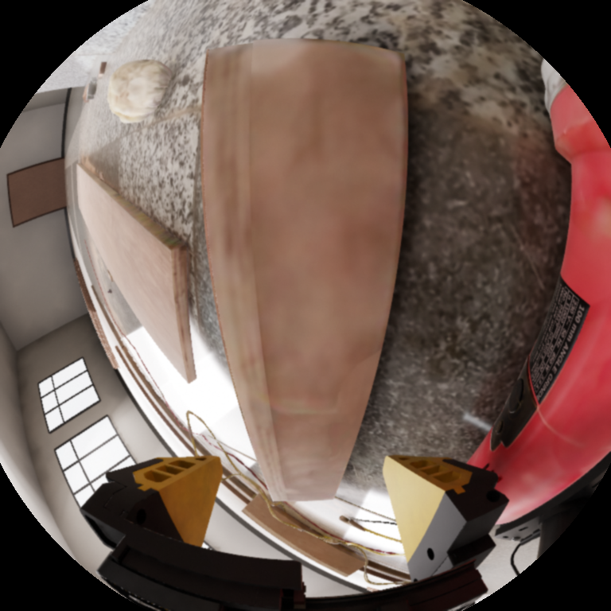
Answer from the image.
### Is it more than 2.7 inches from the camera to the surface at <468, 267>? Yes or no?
Yes.

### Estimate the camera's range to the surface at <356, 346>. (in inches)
4.8 inches.

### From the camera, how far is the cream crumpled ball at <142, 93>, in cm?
13.6 centimeters.

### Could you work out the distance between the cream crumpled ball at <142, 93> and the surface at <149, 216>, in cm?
17.4 centimeters.

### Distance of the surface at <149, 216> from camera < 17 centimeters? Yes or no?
No.

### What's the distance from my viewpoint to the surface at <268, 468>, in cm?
18.7 centimeters.

